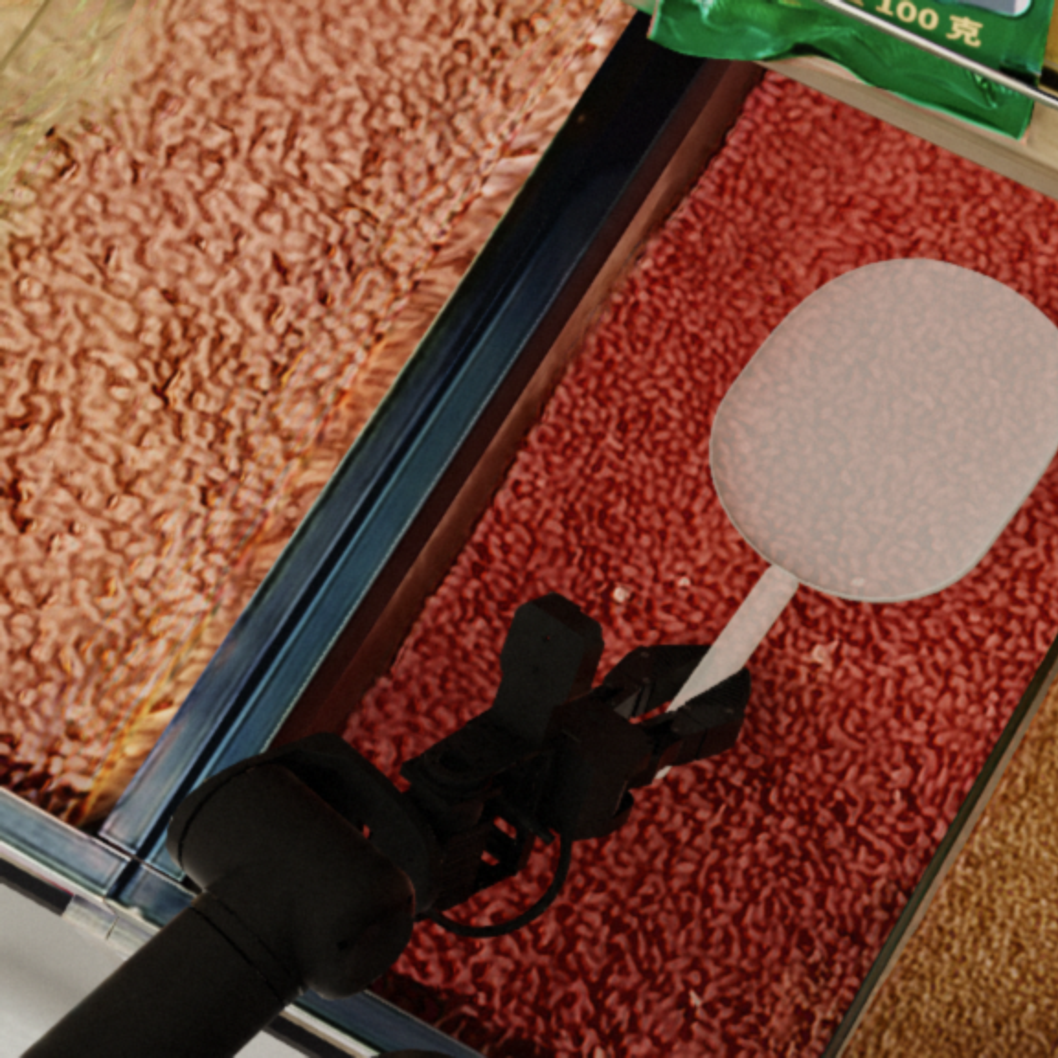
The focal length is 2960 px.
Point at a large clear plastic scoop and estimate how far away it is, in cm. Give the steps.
Pixel: (891, 461)
Edge pixels: (716, 409), (952, 583)
Apparent size = √((952 - 716)² + (583 - 409)²) = 293 px
Physical size ≈ 19.0 cm
Distance from the camera = focal length · physical size / apparent size = 2960 · 19.0 / 293 = 191.9 cm
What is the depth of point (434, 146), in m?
2.042
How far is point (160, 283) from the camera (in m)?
2.010
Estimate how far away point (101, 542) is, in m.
1.938
